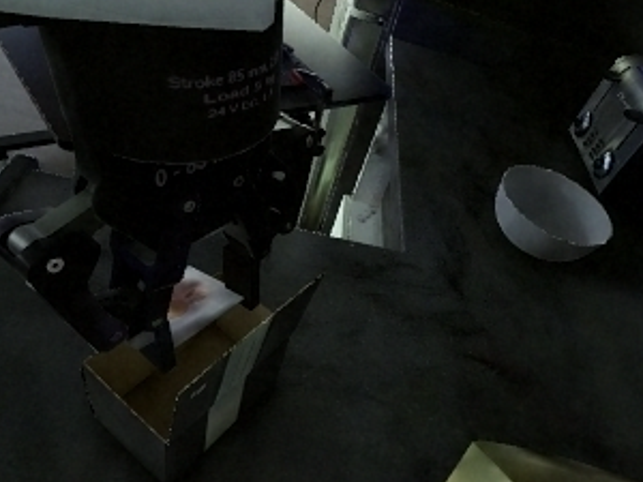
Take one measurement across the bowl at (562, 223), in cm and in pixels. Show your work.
Actual span ≈ 16.6 cm
Opposite edges: (498, 190), (605, 244)
Apparent span = √((605 - 498)² + (244 - 190)²) = 120 px
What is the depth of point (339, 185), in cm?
147.3
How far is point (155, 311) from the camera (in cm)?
20.0
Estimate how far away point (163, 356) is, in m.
0.224
